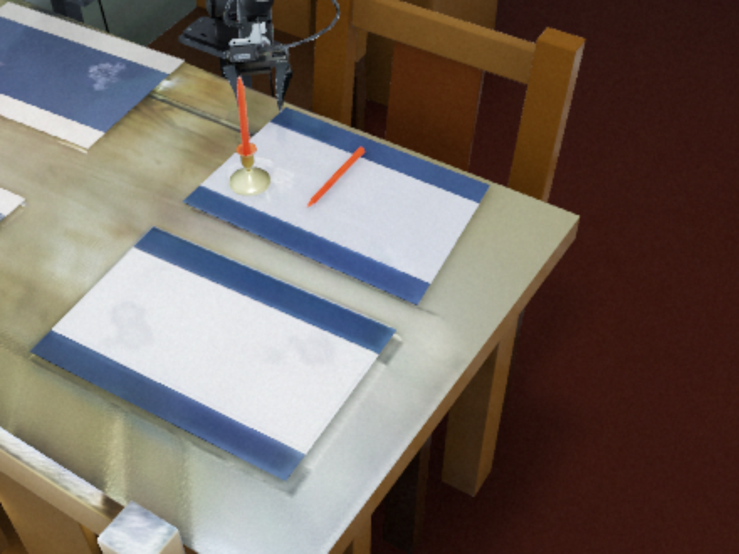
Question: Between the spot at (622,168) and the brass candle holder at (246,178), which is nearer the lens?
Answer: the brass candle holder at (246,178)

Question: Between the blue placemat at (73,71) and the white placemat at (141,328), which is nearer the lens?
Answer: the white placemat

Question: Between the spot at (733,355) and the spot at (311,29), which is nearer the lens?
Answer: the spot at (733,355)

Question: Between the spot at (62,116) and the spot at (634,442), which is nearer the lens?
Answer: the spot at (62,116)

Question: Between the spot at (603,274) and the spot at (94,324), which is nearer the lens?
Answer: the spot at (94,324)

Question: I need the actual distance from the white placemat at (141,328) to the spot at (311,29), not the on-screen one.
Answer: 1.77m

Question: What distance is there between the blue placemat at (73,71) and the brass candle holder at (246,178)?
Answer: 0.49m

